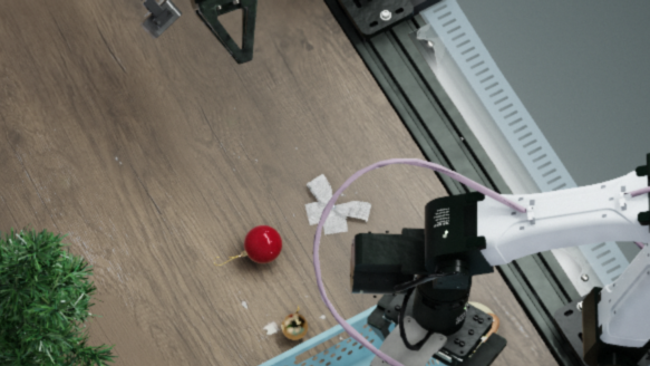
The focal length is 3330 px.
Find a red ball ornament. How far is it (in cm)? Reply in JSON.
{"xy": [268, 248], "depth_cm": 378.9}
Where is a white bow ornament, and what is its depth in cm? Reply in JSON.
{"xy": [331, 224], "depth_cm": 384.0}
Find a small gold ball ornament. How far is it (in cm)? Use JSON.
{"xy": [296, 330], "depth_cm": 376.0}
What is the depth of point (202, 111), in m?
3.910
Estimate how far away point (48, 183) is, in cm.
387.9
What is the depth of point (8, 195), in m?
3.874
